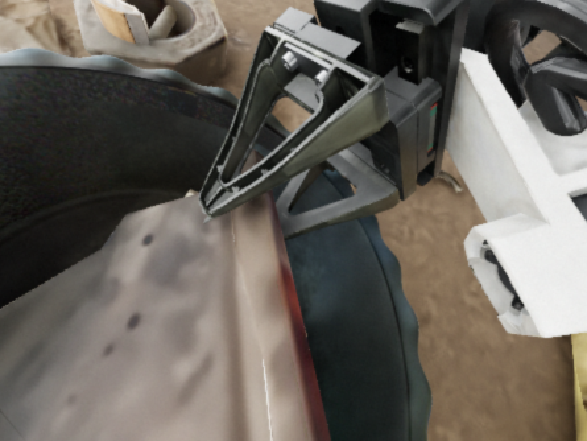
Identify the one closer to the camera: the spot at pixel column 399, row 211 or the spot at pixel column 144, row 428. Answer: spot at pixel column 144, row 428
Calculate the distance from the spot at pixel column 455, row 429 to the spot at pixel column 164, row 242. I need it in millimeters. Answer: 268
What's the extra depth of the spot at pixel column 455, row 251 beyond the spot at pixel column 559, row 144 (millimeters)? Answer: 199
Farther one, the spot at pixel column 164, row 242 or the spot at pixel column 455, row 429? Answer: spot at pixel column 455, row 429
